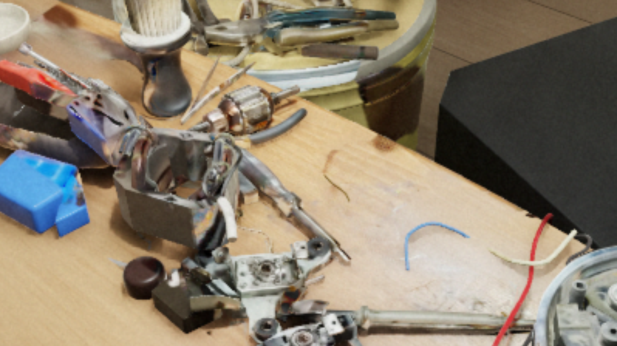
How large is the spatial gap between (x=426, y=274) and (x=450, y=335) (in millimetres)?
54

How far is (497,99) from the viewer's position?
1231 mm

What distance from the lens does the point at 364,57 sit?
92.8cm

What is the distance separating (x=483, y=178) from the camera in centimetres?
118.6

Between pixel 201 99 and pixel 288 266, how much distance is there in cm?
21.6

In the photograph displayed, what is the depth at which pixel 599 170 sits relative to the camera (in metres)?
1.10

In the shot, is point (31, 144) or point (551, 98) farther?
point (551, 98)

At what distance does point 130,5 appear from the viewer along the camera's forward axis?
656 millimetres

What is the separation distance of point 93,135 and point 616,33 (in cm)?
100.4

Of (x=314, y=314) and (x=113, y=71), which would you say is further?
(x=113, y=71)

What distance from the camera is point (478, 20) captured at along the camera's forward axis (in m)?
1.88

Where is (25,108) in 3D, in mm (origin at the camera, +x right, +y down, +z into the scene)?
(-236, -53, 722)

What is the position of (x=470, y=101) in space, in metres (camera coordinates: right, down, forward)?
(0.232, -0.103, 1.230)

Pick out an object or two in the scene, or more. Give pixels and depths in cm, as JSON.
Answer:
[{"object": "blue plastic case", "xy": [50, 184], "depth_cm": 62.0}, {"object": "grey stator", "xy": [204, 217], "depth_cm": 55.8}, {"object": "small dark block", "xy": [181, 301], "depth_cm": 54.6}]

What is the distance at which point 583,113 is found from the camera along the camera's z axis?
120.0 centimetres

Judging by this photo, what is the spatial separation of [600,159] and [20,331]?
0.81 m

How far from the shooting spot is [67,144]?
639mm

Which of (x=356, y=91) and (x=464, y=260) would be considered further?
(x=356, y=91)
